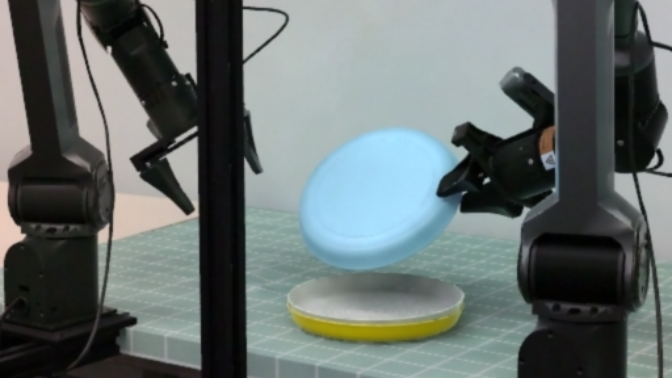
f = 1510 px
Tell me the distance between the camera and the white plate at (x=387, y=302). Reply in plain English. It's 1.61 m away.
Which has more distance from the camera: the spot at pixel (x=259, y=255) or the spot at pixel (x=534, y=97)? Reply in plain English. The spot at pixel (x=259, y=255) is more distant.
Using depth, how far is the white plate at (x=387, y=302) from the yellow plate at (x=331, y=327)? Reply in plain English. roughly 0.13 m
How far off is the blue plate at (x=379, y=173) from the spot at pixel (x=576, y=166)? Reply in plain English. About 0.43 m, straight-line.
